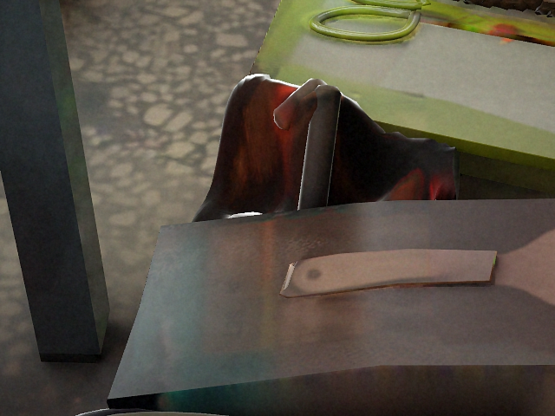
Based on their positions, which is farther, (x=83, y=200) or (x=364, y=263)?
(x=83, y=200)

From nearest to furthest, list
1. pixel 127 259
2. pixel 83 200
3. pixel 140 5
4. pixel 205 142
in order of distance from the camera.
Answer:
pixel 83 200
pixel 127 259
pixel 205 142
pixel 140 5

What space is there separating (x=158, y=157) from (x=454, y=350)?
1.699 ft

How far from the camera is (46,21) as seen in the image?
2.998 ft

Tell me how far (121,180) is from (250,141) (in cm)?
33.2

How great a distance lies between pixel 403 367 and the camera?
0.77 m

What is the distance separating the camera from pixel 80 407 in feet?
3.48

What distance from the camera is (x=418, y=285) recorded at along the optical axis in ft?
2.66

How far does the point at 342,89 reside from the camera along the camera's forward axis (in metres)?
0.93

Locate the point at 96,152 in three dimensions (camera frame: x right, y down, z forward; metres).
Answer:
(-0.140, -0.043, 1.258)

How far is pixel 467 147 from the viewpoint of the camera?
2.946 feet

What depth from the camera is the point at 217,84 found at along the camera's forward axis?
1.32 meters

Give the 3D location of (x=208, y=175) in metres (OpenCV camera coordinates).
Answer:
(-0.052, -0.025, 1.232)

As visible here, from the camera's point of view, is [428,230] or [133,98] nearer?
[428,230]

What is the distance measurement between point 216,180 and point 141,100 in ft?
1.29

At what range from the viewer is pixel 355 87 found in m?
0.94

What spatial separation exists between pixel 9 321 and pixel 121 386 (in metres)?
0.34
